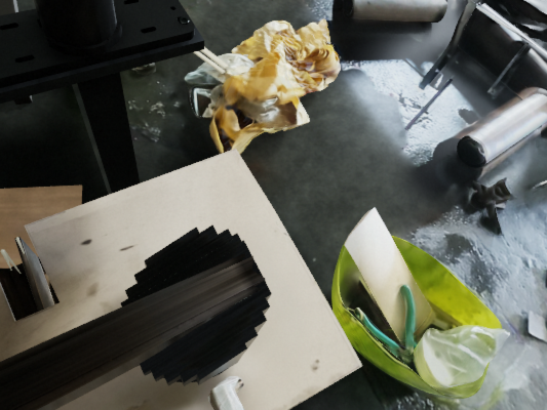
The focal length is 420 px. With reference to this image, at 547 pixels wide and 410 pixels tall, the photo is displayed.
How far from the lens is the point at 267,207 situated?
0.38 meters

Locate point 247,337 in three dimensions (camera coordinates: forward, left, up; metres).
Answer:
(0.265, 0.016, -0.083)

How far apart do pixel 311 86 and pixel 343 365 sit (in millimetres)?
754

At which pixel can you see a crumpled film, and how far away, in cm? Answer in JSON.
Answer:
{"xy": [210, 82], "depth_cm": 97.2}

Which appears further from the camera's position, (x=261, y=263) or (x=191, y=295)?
(x=261, y=263)

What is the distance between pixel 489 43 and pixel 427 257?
28.42 inches

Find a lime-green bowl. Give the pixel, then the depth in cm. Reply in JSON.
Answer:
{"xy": [395, 323], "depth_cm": 75.0}

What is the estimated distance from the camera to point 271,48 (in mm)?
990

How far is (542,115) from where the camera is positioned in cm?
106.6

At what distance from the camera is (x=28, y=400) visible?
0.22 meters

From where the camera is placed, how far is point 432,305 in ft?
2.66

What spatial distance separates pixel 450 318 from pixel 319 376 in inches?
23.01

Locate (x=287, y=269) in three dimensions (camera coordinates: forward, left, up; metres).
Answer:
(0.355, -0.012, -0.054)

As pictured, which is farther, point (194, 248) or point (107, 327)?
point (194, 248)

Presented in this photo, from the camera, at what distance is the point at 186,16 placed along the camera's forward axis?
43.1cm

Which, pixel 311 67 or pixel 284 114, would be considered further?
pixel 311 67

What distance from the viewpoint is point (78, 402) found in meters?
0.29

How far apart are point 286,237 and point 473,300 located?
0.55 m

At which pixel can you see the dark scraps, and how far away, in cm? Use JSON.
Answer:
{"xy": [492, 224], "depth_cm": 94.0}

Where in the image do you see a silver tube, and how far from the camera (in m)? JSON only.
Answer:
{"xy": [486, 149], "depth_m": 0.970}

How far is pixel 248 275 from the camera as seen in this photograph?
10.66 inches
